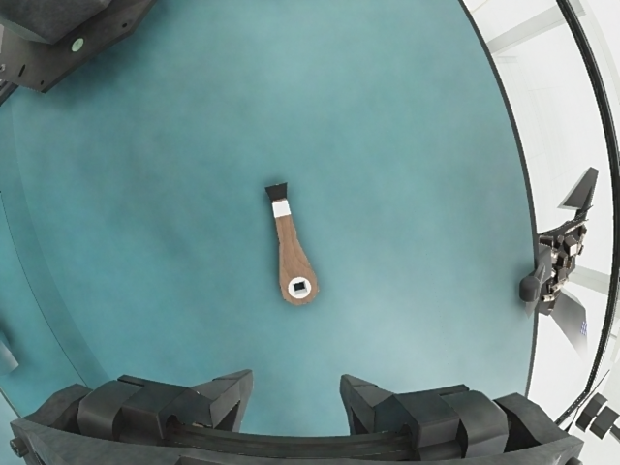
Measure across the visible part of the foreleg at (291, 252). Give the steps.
True size ≈ 8.2 cm
Endpoints: (276, 185), (303, 304)
Size in the image = √((303 − 276)² + (304 − 185)²) = 122 px
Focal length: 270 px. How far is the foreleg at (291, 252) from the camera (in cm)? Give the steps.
Depth = focal length × true size / size in the image = 270 × 8.2 / 122 = 18.1 cm
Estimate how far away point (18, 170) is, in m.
0.141
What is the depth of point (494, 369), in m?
0.240
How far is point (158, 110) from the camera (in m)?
0.158
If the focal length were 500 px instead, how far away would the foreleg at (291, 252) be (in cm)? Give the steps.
Depth = focal length × true size / size in the image = 500 × 8.2 / 122 = 33.6 cm
